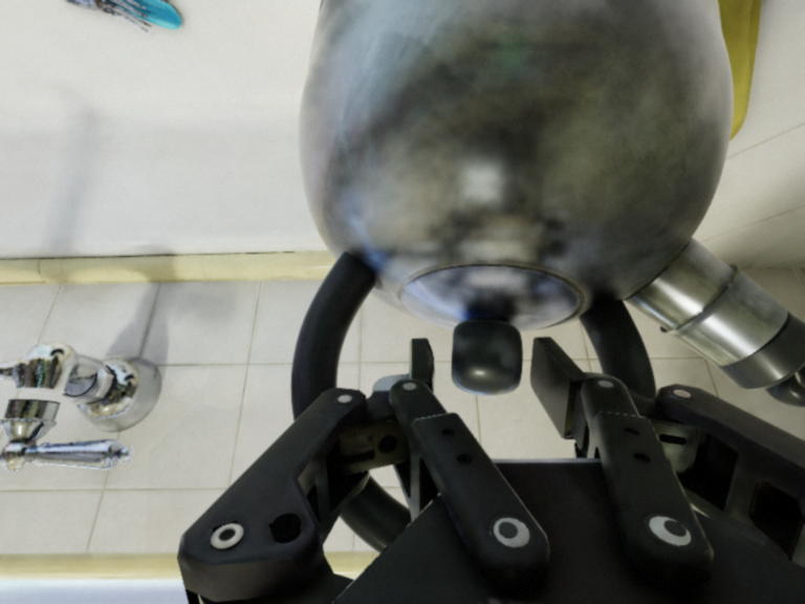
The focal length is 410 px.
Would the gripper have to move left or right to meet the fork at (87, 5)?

I'm going with left.

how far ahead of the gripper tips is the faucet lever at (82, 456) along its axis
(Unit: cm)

Approximately 8.0cm.

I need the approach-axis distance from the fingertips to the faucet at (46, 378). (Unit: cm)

I'd say 11.0cm.

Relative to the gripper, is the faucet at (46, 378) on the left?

Yes.

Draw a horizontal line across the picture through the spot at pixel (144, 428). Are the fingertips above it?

Yes.

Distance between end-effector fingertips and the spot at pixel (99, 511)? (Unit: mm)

372mm from the fingertips.

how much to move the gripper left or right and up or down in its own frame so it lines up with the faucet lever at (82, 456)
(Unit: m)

Go 0.249m left and 0.112m down.

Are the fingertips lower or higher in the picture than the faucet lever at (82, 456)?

In the picture, the fingertips appear higher than the faucet lever at (82, 456).

